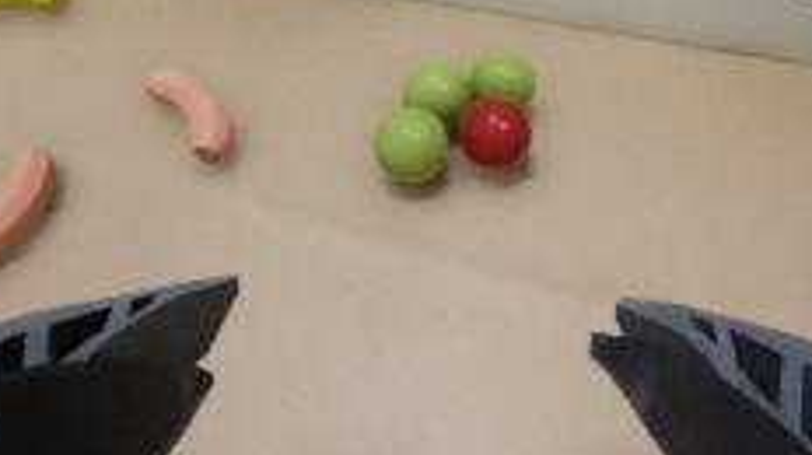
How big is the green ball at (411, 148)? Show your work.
True span ≈ 3.1 cm
Edge pixels: (411, 109), (411, 181)
Apparent span = 181 - 109 = 72 px
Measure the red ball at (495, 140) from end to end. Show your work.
True span ≈ 3.3 cm
Edge pixels: (495, 98), (495, 171)
Apparent span = 171 - 98 = 73 px
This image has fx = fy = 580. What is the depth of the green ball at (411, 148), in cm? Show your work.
Depth = focal length × true span / apparent span = 580 × 3.1 / 72 = 25.0 cm
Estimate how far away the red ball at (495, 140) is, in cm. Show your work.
Depth = focal length × true span / apparent span = 580 × 3.3 / 73 = 26.2 cm
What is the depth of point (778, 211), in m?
0.27
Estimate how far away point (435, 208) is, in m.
0.27
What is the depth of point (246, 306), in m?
0.23
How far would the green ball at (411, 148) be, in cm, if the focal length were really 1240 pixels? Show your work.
Depth = focal length × true span / apparent span = 1240 × 3.1 / 72 = 53.4 cm
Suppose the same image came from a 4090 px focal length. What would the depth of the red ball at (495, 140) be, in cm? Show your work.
Depth = focal length × true span / apparent span = 4090 × 3.3 / 73 = 184.9 cm
